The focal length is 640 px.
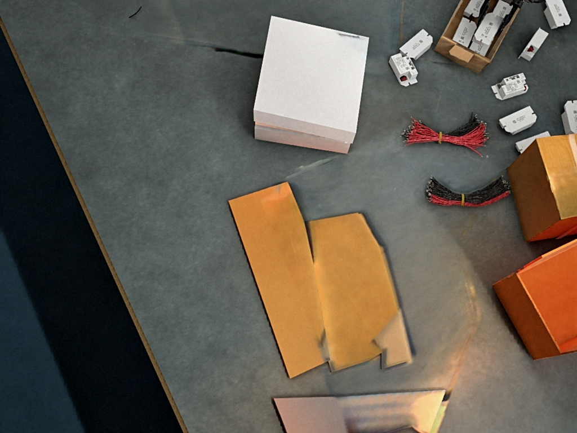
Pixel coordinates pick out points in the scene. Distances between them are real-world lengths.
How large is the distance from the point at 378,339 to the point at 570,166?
20.54 inches

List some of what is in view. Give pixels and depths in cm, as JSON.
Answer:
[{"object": "small white module", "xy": [424, 42], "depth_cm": 152.3}, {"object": "white carton", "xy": [305, 87], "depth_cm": 132.4}]

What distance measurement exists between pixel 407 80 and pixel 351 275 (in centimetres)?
49.0

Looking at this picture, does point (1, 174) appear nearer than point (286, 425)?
No

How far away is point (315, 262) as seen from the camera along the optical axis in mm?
1379

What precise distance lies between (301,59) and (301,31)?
0.066m

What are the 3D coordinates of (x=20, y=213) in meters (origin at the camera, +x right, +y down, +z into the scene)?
(-0.908, -0.010, 2.183)

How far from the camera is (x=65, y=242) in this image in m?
2.160

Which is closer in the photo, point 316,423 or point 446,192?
point 316,423

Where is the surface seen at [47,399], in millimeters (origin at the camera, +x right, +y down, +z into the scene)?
(-755, 571, 2013)

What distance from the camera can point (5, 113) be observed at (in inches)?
90.02

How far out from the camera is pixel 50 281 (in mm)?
2120

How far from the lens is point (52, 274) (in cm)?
212.7

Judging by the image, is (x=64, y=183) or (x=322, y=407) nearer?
(x=322, y=407)

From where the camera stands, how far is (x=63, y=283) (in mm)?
2120

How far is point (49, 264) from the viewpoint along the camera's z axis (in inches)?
84.11

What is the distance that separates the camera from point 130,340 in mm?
2075

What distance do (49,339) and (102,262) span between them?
292 mm
